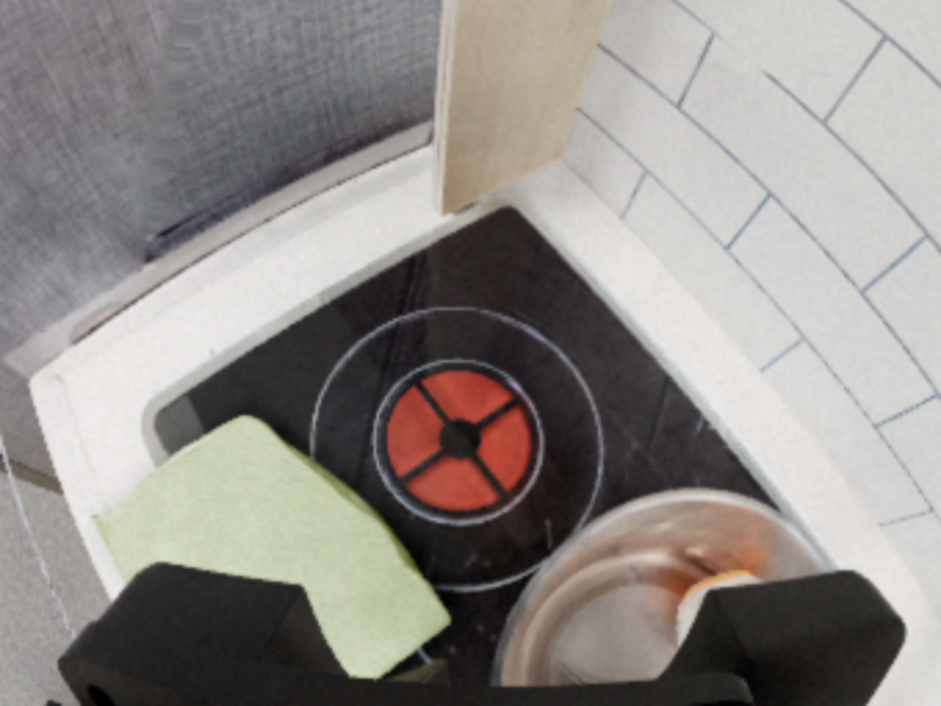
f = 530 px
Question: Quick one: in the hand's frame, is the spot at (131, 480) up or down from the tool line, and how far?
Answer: 3.3 centimetres up

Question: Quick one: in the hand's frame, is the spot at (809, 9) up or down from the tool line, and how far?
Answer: 19.5 centimetres up

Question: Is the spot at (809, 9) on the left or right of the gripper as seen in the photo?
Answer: right

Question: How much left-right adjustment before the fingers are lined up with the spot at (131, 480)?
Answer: 14.4 centimetres to the left

